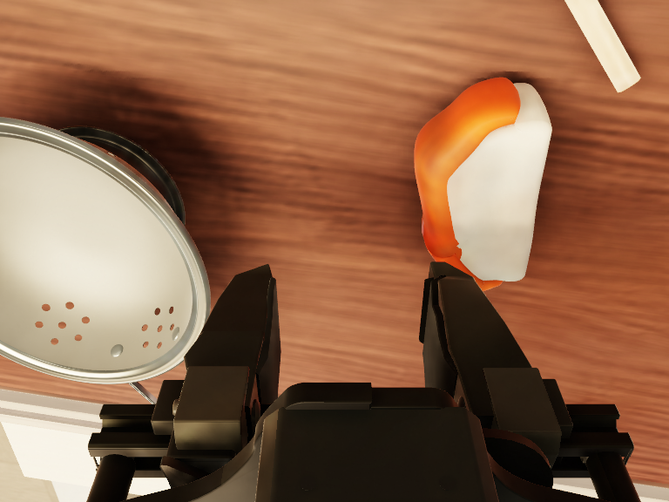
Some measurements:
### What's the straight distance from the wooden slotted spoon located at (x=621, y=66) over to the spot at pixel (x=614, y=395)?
approximately 131mm

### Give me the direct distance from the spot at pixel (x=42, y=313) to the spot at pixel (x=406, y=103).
approximately 142mm

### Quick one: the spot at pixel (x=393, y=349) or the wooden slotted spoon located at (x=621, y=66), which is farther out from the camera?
the spot at pixel (x=393, y=349)

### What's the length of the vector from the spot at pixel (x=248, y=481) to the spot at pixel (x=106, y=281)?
approximately 145mm

